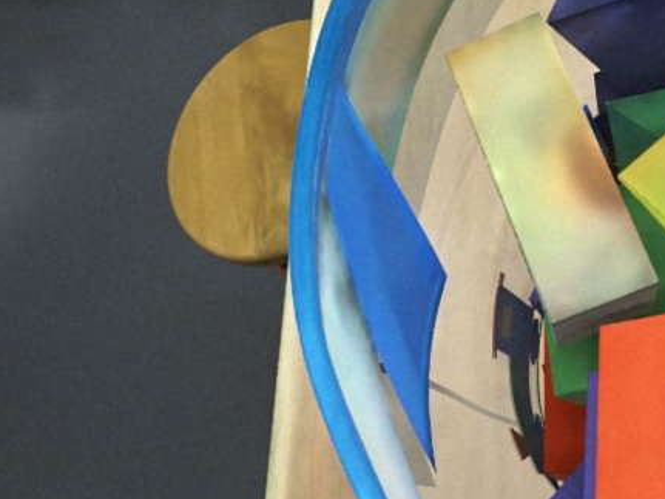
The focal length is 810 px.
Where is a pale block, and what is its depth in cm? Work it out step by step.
Location: (557, 190)
Endpoints: (500, 198), (604, 158)
Size in the image = √((604 − 500)² + (198 − 158)²) = 111 px
Physical size ≈ 3.5 cm
Depth = focal length × physical size / size in the image = 810 × 3.5 / 111 = 25.5 cm
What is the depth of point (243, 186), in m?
1.019
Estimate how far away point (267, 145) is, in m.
1.021
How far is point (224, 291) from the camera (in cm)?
183.0
